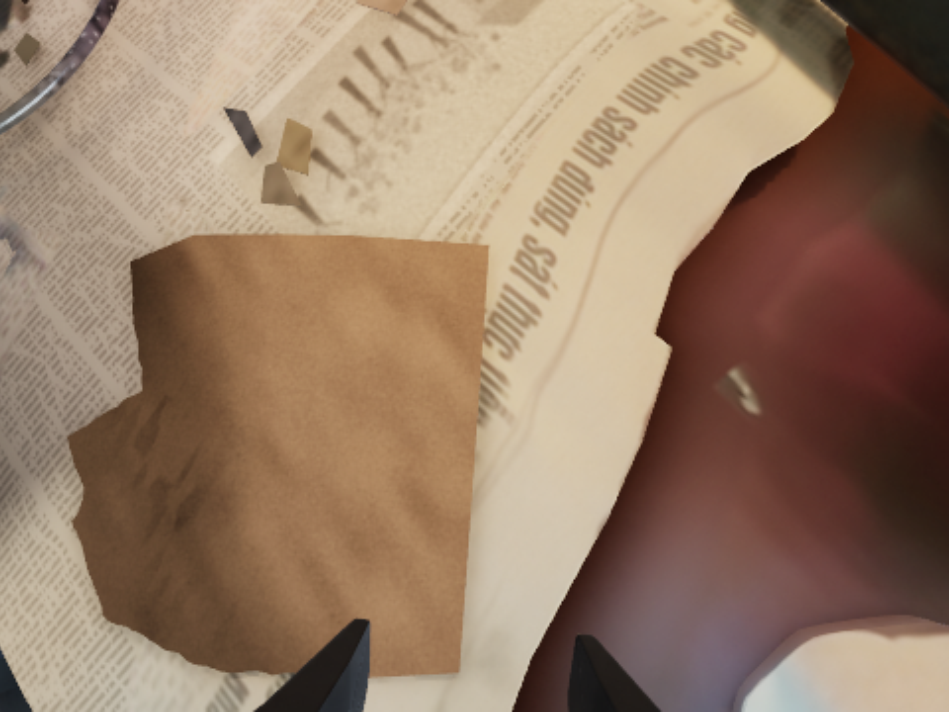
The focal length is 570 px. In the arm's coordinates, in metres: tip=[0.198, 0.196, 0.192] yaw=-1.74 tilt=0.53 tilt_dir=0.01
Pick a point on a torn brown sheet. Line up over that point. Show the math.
Torn brown sheet: pixel (339, 509)
Going straight down, the gripper lands at: (498, 583)
Offset right in the image ≈ -0.057 m
Offset up in the image ≈ 0.020 m
Image right, in the arm's axes = (cos(yaw), sin(yaw)) = (cos(-1.74), sin(-1.74)) = (-0.168, -0.986)
Image up, in the arm's axes = (-sin(yaw), cos(yaw)) = (0.986, -0.168)
Move = offset right · image right + offset up · image up = -0.057 · (-0.168, -0.986) + 0.020 · (0.986, -0.168) = (0.029, 0.053) m
New position = tip + move = (0.198, 0.196) + (0.029, 0.053) = (0.227, 0.249) m
Length of the move = √(0.029² + 0.053²) = 0.060 m
Lined up to begin with (within 0.02 m)? 0.060 ≥ 0.02, so no
